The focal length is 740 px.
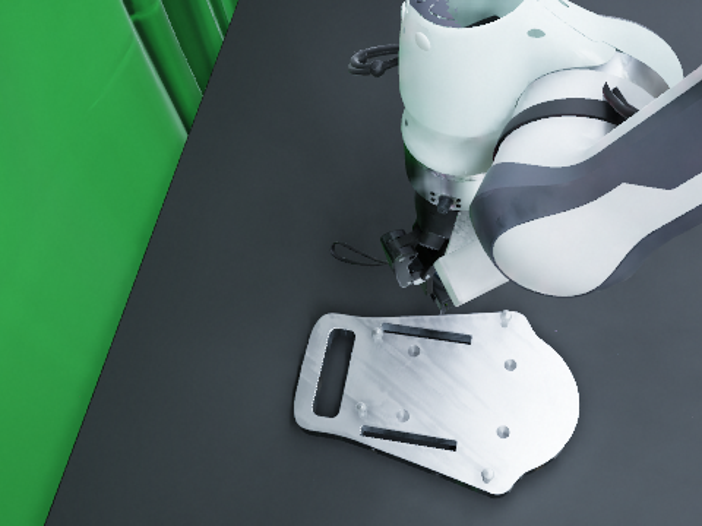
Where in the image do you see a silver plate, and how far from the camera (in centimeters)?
(487, 417), 72.7 centimeters

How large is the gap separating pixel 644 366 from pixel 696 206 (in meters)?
0.449

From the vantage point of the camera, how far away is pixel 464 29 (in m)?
0.411

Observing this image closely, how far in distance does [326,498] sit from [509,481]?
0.582 feet

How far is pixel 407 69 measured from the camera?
0.460 metres

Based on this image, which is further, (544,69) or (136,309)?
(136,309)

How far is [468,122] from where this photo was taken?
0.466 m

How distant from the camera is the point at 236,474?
74.8 cm

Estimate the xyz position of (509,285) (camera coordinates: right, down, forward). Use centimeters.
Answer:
(17.5, 2.5, 81.4)

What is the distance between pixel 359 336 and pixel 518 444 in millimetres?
195

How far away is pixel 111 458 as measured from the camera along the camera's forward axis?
0.770 metres

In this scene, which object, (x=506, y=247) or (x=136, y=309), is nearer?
(x=506, y=247)

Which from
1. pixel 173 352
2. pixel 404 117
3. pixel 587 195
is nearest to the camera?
pixel 587 195

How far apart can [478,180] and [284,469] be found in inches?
14.96

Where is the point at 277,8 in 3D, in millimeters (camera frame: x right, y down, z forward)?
(-104, -359, 1054)

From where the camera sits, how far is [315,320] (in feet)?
2.686

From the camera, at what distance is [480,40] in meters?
0.414

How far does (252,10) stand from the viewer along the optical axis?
3.464ft
